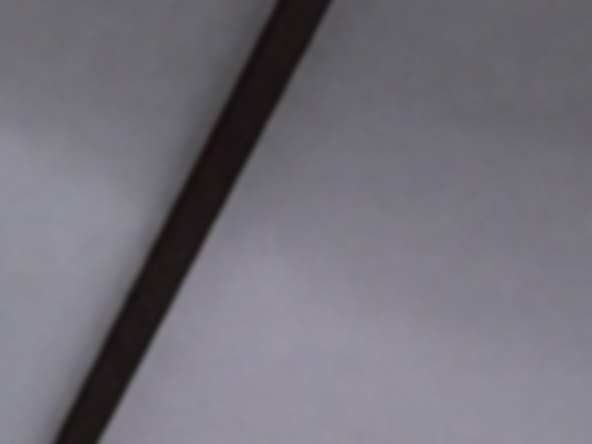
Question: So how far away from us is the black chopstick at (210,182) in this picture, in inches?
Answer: 6.0 in

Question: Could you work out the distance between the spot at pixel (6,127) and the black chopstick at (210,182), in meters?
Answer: 0.024 m

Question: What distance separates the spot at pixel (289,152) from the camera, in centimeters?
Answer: 15.5 cm

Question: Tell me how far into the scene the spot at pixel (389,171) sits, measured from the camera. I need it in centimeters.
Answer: 15.7 cm

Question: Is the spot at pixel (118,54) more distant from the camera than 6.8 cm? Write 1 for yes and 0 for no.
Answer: 1

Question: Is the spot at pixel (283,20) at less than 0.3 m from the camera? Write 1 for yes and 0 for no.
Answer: 1

